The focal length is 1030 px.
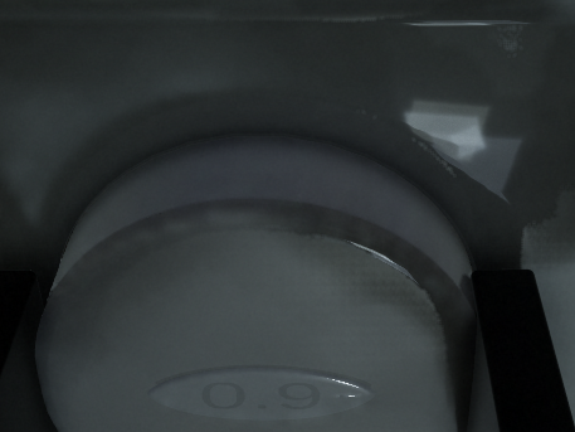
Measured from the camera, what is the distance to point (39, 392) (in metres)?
0.114

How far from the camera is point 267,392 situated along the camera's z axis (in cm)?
11.2

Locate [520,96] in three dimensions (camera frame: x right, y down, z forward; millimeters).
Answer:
(24, -12, 104)

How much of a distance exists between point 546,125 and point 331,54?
24 millimetres

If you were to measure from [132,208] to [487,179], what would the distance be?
0.038 meters

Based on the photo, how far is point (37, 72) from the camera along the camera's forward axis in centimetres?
10.5

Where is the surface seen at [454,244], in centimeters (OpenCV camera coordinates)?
(1.8, 0.3, 11.2)

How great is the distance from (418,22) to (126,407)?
0.172ft

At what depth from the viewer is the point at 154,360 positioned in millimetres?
110

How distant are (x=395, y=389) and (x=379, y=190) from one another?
0.073ft

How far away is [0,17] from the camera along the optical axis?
0.333 feet

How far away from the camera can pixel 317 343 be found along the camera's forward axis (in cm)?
10.8

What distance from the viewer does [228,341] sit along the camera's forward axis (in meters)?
0.108

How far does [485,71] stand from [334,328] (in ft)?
0.100

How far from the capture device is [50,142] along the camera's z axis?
4.31 inches

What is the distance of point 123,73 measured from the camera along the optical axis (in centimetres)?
10.5

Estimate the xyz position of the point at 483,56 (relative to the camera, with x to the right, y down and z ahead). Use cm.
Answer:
(2.0, -1.6, 10.2)
